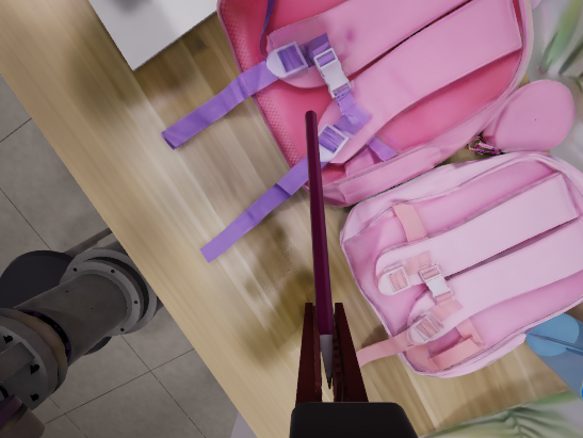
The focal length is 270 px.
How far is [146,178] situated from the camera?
0.40 metres

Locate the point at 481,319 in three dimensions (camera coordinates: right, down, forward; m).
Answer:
(0.267, 0.141, 0.358)

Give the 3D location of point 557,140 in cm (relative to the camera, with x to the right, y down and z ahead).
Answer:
(33.0, -9.7, 31.9)

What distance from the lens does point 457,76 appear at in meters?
0.28

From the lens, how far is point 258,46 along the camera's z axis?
317 millimetres

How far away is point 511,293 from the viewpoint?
1.108 feet

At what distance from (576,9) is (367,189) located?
0.28m

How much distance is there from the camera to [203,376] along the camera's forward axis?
54.12 inches

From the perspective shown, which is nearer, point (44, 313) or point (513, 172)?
point (513, 172)

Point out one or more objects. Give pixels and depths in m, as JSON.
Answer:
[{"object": "pink backpack", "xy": [447, 244], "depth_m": 0.335}, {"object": "dark magenta pencil", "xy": [319, 210], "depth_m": 0.150}]

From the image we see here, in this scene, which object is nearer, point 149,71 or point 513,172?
point 513,172

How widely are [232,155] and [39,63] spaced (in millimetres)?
274

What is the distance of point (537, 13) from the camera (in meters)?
0.31

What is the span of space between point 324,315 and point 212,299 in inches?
13.95

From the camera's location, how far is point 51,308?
1.151 ft

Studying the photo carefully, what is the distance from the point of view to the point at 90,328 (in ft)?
1.23

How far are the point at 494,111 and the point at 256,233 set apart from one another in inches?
13.01

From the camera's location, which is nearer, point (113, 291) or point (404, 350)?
point (404, 350)
